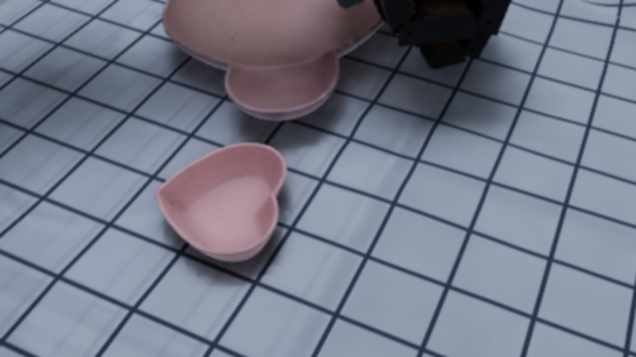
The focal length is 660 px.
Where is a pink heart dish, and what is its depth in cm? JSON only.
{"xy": [224, 187], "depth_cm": 38.1}
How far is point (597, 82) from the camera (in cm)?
47.0
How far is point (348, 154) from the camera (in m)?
0.409
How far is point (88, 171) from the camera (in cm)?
39.2
